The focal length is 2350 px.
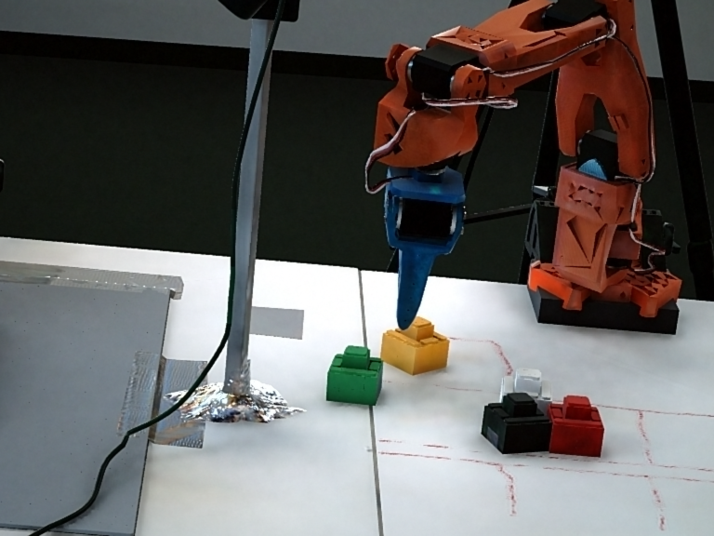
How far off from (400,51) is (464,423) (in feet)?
0.779

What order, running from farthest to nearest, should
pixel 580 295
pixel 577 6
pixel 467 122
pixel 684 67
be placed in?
pixel 684 67, pixel 580 295, pixel 577 6, pixel 467 122

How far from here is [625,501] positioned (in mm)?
1392

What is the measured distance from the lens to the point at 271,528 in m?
1.311

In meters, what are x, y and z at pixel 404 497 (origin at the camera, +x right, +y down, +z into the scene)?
(0.028, 0.133, 1.364)

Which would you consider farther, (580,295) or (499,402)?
(580,295)

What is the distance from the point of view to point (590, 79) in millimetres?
1587

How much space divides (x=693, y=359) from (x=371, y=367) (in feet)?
0.863

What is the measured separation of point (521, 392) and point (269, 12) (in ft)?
0.984

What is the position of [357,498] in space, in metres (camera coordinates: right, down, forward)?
(0.000, 0.133, 1.360)

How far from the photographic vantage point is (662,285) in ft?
5.555

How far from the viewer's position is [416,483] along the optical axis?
1.385 metres

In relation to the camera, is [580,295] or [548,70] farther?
[580,295]

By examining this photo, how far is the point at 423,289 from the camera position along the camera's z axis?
4.863 feet

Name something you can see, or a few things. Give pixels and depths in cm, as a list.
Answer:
- green block [359,386]: 149.0 cm
- black block [516,435]: 143.9 cm
- red block [582,428]: 144.4 cm
- yellow-orange block [408,353]: 154.9 cm

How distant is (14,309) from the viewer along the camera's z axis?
1.585 m

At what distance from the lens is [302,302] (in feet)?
5.460

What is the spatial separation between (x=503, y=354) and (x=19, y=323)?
32.8 cm
